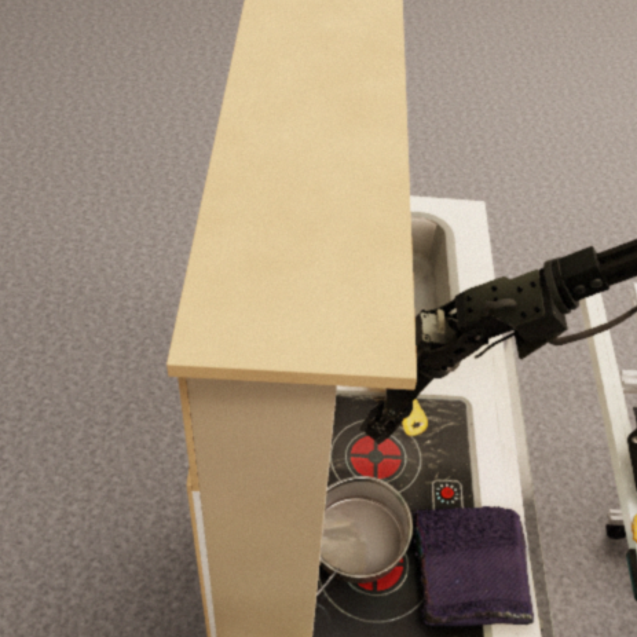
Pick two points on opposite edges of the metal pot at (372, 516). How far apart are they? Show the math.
True span ≈ 9.7 cm
Opposite edges: (362, 583), (372, 477)
Span in pixels = √((372 - 362)² + (583 - 477)²) = 106 px
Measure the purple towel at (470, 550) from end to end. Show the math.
True span ≈ 10.9 cm
Opposite edges: (468, 507), (476, 625)
Span in pixels = √((476 - 468)² + (625 - 507)²) = 118 px
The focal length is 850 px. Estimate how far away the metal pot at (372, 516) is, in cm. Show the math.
Depth = focal length × true span / span in pixels = 850 × 9.7 / 106 = 77.8 cm
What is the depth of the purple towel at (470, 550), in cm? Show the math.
Depth = focal length × true span / span in pixels = 850 × 10.9 / 118 = 78.5 cm
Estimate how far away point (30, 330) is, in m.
1.720
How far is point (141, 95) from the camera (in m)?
2.292
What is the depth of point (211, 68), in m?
2.415
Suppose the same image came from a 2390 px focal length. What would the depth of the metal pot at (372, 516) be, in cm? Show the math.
Depth = focal length × true span / span in pixels = 2390 × 9.7 / 106 = 218.7 cm
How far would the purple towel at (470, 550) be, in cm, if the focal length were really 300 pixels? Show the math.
Depth = focal length × true span / span in pixels = 300 × 10.9 / 118 = 27.7 cm
